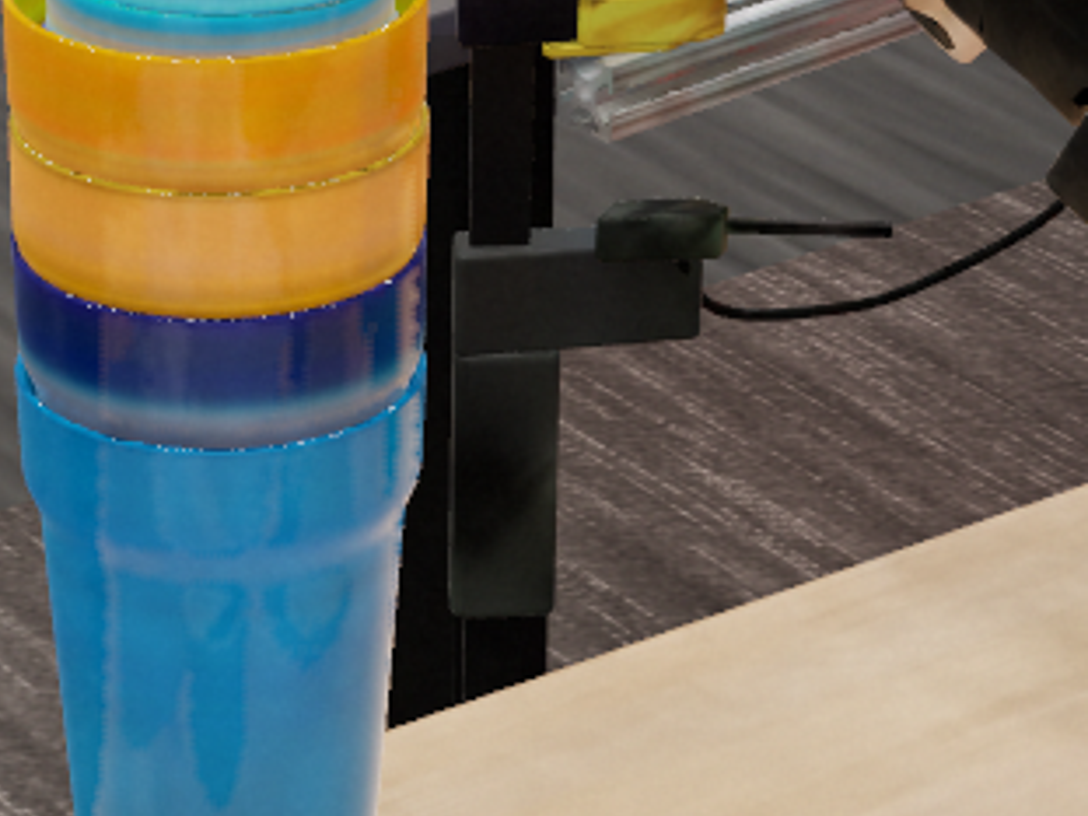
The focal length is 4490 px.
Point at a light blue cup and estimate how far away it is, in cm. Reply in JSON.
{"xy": [64, 1], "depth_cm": 90.3}
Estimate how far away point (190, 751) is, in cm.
97.0
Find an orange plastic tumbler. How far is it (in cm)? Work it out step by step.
Position in the image: (299, 103)
Opposite edges: (7, 69), (425, 73)
Apparent span = √((425 - 7)² + (73 - 69)²) = 418 px
Physical span ≈ 8.5 cm
Depth = focal length × physical span / apparent span = 4490 × 8.5 / 418 = 91.3 cm
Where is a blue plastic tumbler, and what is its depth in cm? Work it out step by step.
Position in the image: (194, 765)
Opposite edges: (52, 626), (394, 626)
Apparent span = 394 - 52 = 342 px
Physical span ≈ 7.4 cm
Depth = focal length × physical span / apparent span = 4490 × 7.4 / 342 = 97.2 cm
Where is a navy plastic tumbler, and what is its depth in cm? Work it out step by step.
Position in the image: (267, 393)
Opposite edges: (18, 343), (422, 336)
Apparent span = √((422 - 18)² + (343 - 336)²) = 404 px
Physical span ≈ 8.5 cm
Depth = focal length × physical span / apparent span = 4490 × 8.5 / 404 = 94.5 cm
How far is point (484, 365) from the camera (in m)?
1.419
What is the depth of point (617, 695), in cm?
113.5
